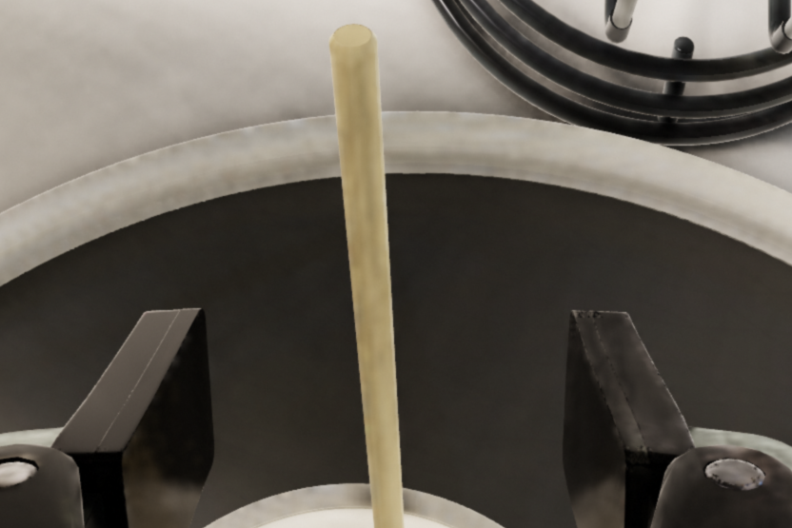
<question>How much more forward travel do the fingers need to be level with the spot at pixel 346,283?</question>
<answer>15.2 cm</answer>
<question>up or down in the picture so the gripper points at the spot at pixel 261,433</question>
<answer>Down</answer>
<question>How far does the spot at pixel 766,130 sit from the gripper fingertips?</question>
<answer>21.4 cm</answer>
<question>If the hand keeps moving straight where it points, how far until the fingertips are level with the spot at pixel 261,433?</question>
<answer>13.2 cm</answer>
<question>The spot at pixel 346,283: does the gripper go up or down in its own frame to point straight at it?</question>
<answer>Down</answer>
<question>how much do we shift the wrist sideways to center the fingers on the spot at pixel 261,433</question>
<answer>Left: 3.8 cm</answer>
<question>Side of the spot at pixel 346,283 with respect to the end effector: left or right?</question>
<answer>Left</answer>
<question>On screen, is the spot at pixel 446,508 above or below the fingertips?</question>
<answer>Below</answer>
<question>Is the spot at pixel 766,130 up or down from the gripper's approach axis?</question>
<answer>Down</answer>
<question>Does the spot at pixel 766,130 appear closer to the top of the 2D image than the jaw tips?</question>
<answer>Yes</answer>
